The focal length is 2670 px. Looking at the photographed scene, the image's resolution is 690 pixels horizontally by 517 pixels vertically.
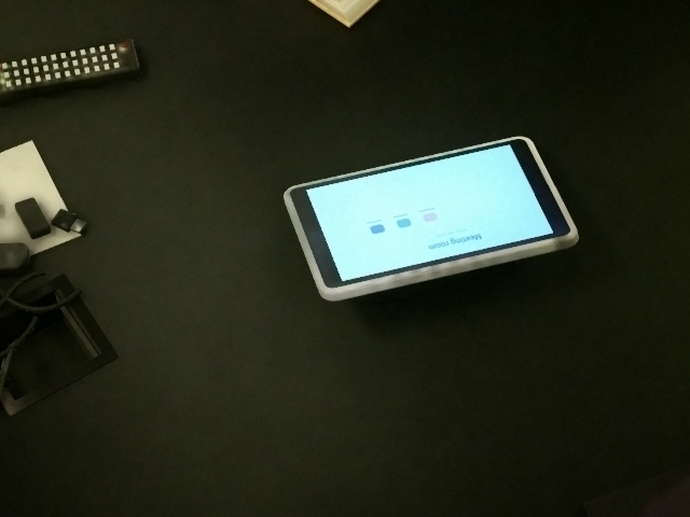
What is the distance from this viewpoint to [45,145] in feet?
9.166

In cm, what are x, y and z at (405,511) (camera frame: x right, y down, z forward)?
(5.8, 24.1, 254.3)

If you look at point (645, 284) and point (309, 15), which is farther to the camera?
point (309, 15)

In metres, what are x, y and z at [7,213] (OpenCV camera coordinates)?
(-0.348, -0.046, 2.743)

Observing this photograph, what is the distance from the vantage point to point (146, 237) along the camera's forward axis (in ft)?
8.944

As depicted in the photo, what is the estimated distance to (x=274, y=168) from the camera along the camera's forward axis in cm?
277.2

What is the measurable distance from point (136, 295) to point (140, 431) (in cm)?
15.9

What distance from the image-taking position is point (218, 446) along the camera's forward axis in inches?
101.82

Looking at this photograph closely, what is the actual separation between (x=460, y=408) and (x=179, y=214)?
1.208ft

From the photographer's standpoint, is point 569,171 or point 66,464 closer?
point 66,464

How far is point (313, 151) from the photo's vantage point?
2784mm

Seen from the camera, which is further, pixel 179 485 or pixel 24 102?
pixel 24 102

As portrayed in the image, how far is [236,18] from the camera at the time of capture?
2.885 meters

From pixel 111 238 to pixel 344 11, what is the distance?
1.211 ft

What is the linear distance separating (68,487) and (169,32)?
0.565 metres

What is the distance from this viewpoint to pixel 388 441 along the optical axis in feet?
8.485

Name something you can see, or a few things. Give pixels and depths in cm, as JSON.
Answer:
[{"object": "small dongle", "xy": [61, 217], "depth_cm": 273.2}, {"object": "tablet", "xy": [435, 211], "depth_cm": 267.0}, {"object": "black remote control", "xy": [82, 72], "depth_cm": 282.0}, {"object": "small adapter", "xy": [38, 222], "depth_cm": 271.9}]

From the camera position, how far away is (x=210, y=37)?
2.872 metres
